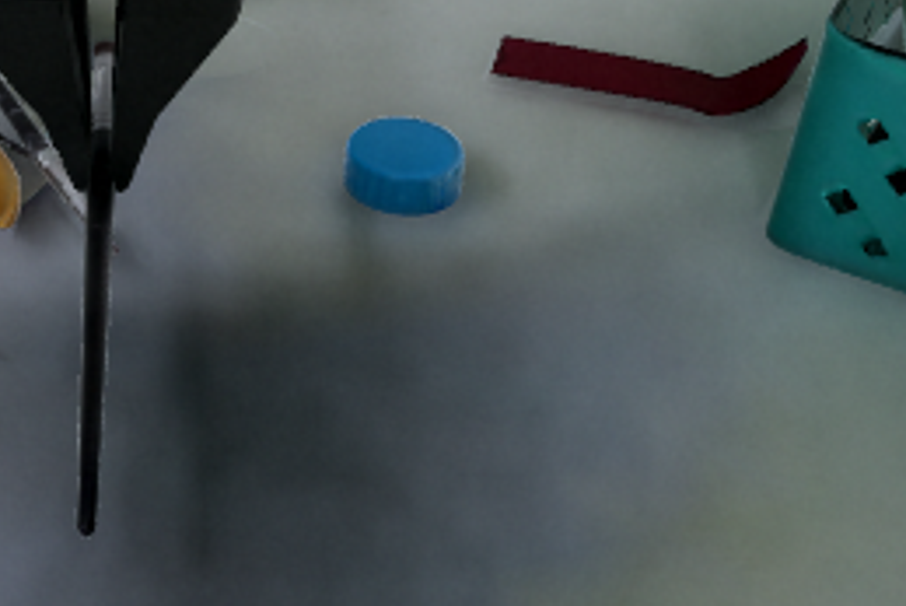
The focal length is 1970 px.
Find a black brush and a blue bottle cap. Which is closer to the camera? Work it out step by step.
Black brush: at (92, 306), depth ≈ 35.9 cm
Blue bottle cap: at (407, 187), depth ≈ 48.7 cm
Compare the depths: 35.9 < 48.7
Answer: black brush
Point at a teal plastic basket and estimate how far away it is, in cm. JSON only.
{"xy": [869, 75], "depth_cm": 46.0}
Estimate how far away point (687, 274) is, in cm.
48.3
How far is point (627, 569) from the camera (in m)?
0.397
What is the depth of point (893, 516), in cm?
41.8
